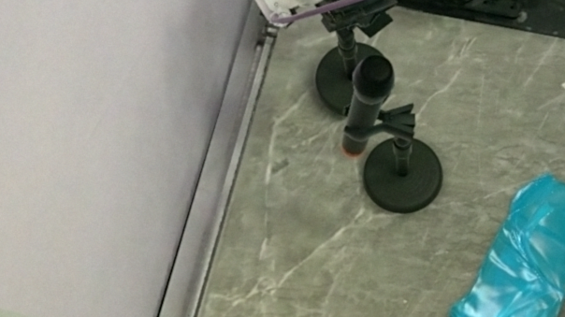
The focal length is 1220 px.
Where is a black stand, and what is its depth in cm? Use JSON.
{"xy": [417, 182], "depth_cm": 171.1}
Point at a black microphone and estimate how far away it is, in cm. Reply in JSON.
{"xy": [372, 83], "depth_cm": 139.4}
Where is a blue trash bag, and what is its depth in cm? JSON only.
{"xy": [534, 295], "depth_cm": 164.9}
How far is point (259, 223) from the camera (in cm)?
172.7
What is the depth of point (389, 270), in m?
1.685
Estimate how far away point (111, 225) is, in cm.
145.1
